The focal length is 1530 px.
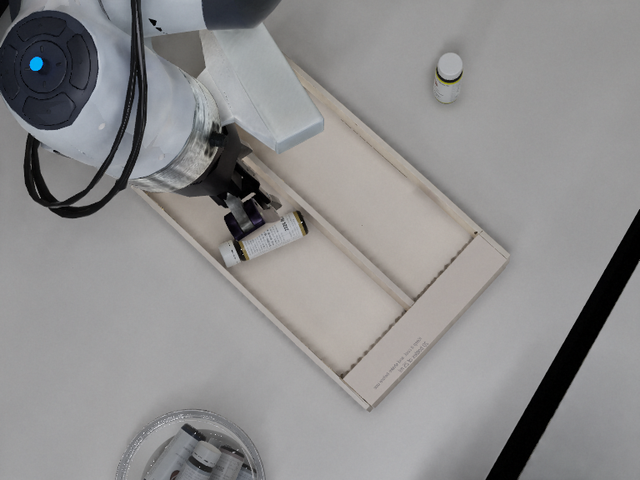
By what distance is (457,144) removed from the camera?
1.359m

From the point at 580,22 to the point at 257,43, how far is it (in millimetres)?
416

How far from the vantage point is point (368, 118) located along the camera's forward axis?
1367 mm

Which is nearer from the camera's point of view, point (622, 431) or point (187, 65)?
point (622, 431)

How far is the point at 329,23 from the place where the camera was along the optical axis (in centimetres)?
138.8

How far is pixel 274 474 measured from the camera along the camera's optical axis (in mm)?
1300

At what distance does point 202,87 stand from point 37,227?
350mm

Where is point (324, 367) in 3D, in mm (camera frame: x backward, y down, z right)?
(-1291, 108, 4)

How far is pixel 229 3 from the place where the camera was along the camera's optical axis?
95.0 centimetres

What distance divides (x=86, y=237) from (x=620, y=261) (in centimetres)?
49.8

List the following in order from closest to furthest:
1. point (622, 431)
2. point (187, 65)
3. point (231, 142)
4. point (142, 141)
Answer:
point (142, 141)
point (231, 142)
point (622, 431)
point (187, 65)

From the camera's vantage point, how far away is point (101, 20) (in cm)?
94.7

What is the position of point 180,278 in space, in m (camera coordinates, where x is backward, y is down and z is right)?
(-1.341, 0.034, -0.123)

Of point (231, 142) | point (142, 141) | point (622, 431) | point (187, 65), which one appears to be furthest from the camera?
point (187, 65)

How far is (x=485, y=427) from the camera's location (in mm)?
1302

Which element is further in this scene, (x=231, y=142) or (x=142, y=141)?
(x=231, y=142)

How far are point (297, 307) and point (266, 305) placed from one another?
0.091 ft

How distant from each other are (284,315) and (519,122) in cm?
27.1

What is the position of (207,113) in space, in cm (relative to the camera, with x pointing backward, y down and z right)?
(-104.7, -8.7, -7.7)

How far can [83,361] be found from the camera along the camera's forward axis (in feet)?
4.356

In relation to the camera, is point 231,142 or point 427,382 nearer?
point 231,142

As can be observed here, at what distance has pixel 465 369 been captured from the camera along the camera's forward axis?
1.314 metres

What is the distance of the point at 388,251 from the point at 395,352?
9.7 centimetres
